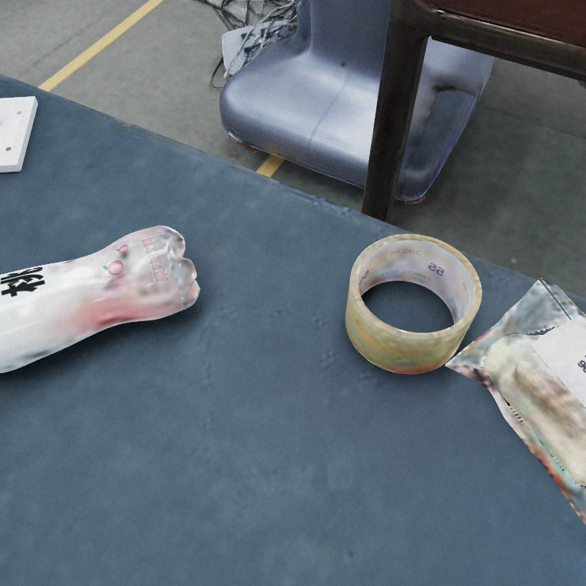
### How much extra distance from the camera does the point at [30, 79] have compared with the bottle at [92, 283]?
145.0 centimeters.

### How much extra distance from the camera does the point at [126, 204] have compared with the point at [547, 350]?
13.0 centimeters.

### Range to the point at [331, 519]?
35.1 centimeters.

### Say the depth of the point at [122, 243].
39.3 centimeters.

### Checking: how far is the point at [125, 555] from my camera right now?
34.0 centimeters.

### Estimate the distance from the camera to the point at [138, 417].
38.9 centimeters.

